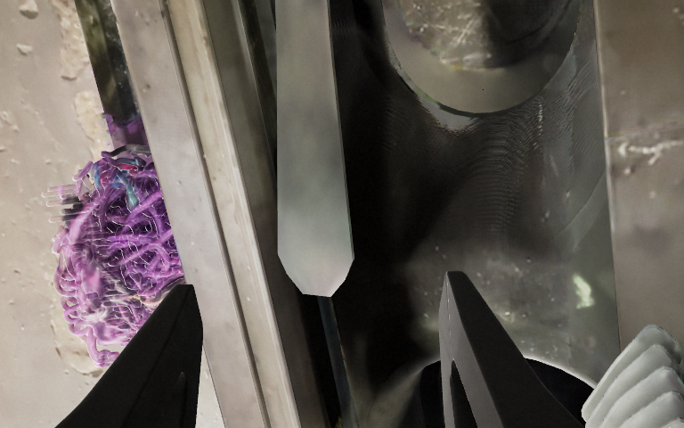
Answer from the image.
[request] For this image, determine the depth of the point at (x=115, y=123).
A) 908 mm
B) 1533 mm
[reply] A
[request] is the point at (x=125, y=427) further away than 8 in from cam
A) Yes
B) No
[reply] B
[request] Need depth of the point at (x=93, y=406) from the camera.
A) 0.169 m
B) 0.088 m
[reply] B
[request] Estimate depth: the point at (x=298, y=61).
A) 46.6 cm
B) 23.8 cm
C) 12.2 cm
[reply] C
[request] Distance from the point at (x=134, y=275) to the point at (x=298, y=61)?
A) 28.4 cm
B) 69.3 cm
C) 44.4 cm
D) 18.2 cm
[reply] B
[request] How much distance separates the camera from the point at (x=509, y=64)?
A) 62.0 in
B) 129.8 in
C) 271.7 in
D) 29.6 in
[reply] D
